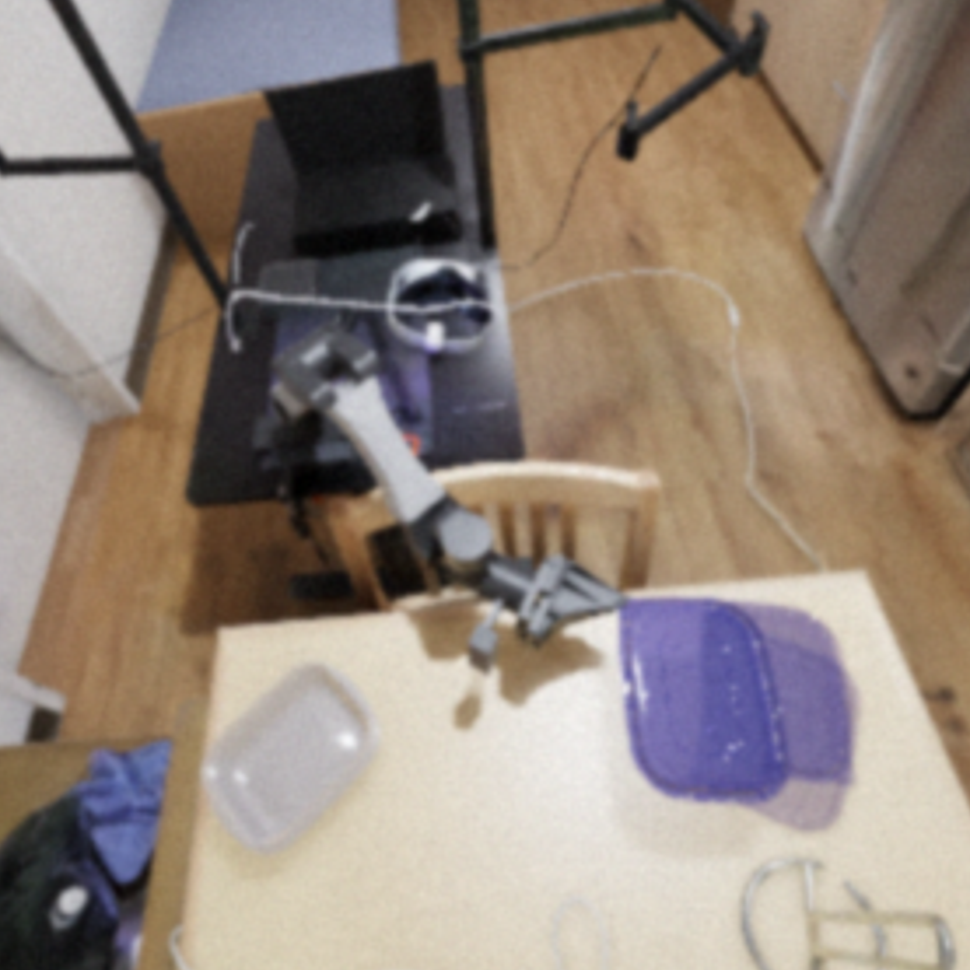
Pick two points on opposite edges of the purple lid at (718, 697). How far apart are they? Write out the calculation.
Real size ≈ 16.2 cm
Edges: (627, 710), (776, 689)
Size in pixels = sqrt((776 - 627)^2 + (710 - 689)^2) = 150 px
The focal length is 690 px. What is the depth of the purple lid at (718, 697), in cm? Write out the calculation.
Depth = focal length * real size / size in pixels = 690 * 16.2 / 150 = 74.5 cm
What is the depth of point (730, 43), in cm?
94.2
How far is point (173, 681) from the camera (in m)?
1.800
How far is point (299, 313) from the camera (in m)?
1.413
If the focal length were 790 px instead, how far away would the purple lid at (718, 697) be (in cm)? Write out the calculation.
Depth = focal length * real size / size in pixels = 790 * 16.2 / 150 = 85.3 cm
